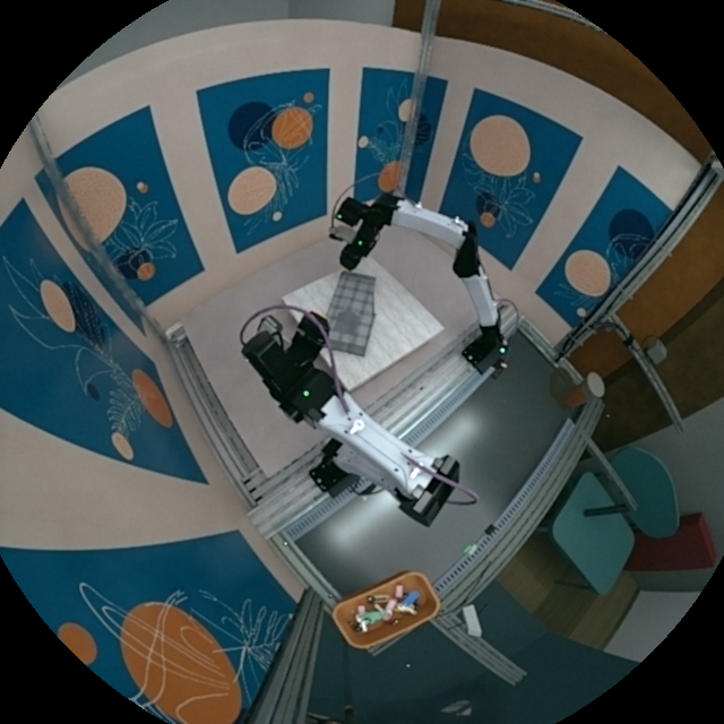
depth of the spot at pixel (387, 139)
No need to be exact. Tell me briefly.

It's roughly 35 in from the lens.

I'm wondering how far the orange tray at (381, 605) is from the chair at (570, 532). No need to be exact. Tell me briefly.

They're about 40 in apart.

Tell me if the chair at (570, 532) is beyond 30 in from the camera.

yes

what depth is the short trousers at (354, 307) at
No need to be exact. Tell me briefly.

The camera is 33 in from the short trousers at (354, 307).

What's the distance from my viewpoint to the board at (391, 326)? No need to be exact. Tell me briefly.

The depth is 33 in.

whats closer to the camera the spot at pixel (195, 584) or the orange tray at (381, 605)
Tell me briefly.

the spot at pixel (195, 584)

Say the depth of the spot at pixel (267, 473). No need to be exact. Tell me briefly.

That's 28 in.

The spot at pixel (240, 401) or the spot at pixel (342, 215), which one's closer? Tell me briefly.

That would be the spot at pixel (342, 215).

